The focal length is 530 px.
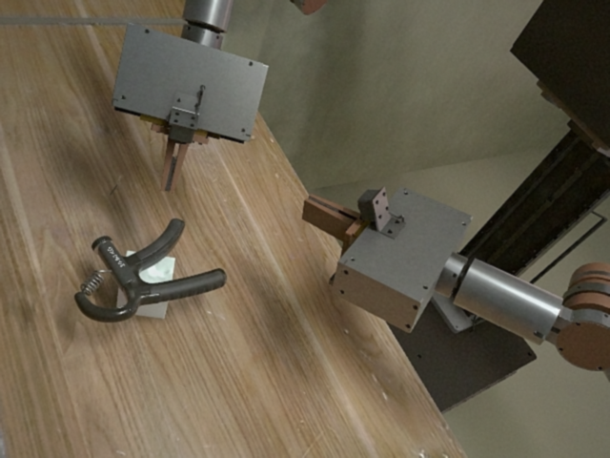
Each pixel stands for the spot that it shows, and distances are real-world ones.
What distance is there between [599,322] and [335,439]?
0.994 feet

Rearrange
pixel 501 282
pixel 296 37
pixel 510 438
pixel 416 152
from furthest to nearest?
pixel 416 152, pixel 510 438, pixel 296 37, pixel 501 282

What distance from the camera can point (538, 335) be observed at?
0.470 meters

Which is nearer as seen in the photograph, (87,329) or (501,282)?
(501,282)

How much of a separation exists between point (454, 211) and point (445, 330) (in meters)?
0.915

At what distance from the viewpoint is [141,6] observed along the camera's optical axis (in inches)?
39.19

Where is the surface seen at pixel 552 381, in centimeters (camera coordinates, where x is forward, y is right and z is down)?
(189.8, 88.4, 54.3)

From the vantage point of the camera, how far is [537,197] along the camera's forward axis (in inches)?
47.16

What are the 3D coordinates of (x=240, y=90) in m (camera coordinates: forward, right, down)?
(0.556, -0.067, -0.145)

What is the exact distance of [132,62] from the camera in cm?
52.6

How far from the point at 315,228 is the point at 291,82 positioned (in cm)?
92.0

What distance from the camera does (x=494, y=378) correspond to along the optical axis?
4.426 ft

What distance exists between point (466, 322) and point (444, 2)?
96.8 centimetres

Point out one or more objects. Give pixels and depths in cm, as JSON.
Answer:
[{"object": "black grip strengthener", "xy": [175, 288], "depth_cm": 56.7}]

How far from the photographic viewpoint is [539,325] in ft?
1.521

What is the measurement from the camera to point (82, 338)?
1.887ft

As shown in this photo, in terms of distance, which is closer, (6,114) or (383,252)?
(383,252)

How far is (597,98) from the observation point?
763 mm
